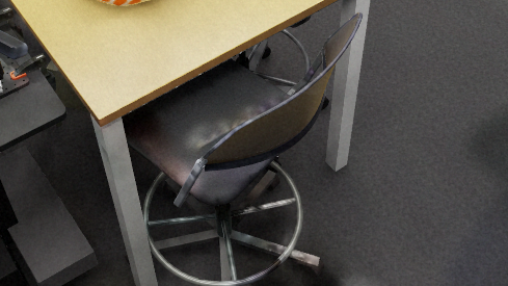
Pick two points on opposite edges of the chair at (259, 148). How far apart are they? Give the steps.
Real size ≈ 64.1 cm
Edge pixels: (241, 65), (284, 262)
Size in the image = √((284 - 241)² + (262 - 65)²) = 202 px
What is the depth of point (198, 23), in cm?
204.2
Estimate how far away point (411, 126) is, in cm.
298.5
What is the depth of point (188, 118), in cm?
210.3
